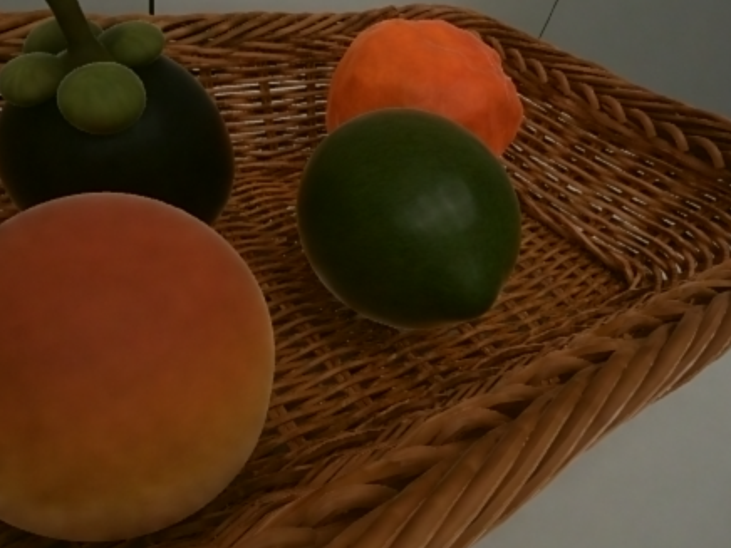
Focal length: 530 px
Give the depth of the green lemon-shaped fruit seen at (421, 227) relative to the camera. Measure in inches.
5.0
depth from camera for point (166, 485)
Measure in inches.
3.3
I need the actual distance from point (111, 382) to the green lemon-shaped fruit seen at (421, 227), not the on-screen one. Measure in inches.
3.0
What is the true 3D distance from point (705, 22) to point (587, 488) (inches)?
24.8
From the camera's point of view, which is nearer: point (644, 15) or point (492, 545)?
point (492, 545)
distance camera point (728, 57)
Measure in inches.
25.6
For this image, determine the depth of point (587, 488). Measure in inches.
6.5
